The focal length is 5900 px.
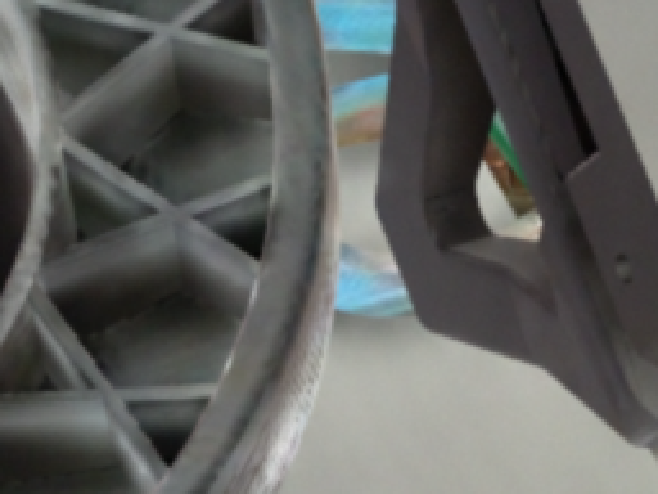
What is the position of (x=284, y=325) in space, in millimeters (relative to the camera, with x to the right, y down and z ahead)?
(-5, 8, 627)

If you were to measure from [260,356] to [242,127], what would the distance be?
3.9 cm

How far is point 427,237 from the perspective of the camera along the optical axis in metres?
0.550

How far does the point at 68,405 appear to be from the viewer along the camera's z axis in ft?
2.054

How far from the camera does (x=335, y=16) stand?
83.7 centimetres

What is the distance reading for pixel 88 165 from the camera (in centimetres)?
63.8

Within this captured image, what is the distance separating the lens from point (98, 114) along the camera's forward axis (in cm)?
64.5

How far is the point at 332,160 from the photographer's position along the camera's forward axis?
2.096ft

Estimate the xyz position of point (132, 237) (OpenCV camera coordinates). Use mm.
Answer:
(-21, -1, 634)

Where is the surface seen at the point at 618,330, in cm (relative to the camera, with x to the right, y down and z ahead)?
(2.4, 0.7, 48.7)

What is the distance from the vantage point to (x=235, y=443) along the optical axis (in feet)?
2.038

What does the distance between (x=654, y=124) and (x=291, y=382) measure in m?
0.174

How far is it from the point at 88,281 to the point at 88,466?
0.020 m

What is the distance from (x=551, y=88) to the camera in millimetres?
485

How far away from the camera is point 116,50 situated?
65.1 cm
